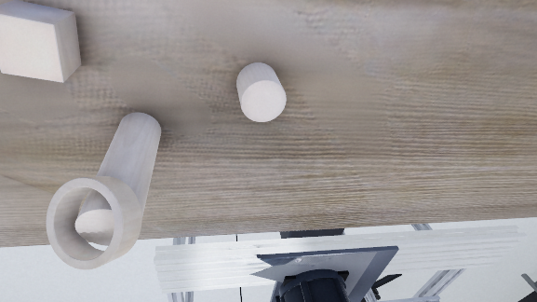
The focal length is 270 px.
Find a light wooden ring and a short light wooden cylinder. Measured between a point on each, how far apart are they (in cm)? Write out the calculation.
Light wooden ring: at (120, 199), depth ≈ 12.1 cm
Short light wooden cylinder: at (268, 95), depth ≈ 16.7 cm
Gap across the image ≈ 9.0 cm
Depth gap = 16.7 − 12.1 = 4.6 cm
Distance = √(gap across the image² + depth gap²) = √(9.0² + 4.6²) = 10.1 cm
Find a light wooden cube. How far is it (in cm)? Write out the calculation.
Location: (23, 41)
Opposite edges: (26, 76), (37, 4)
Span in pixels = √((37 − 26)² + (76 − 4)²) = 73 px
Real span ≈ 3.9 cm
Distance from the camera = focal length × real span ÷ span in pixels = 270 × 3.9 ÷ 73 = 14.4 cm
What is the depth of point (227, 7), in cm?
16.2
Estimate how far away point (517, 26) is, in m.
0.191
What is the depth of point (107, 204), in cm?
12.9
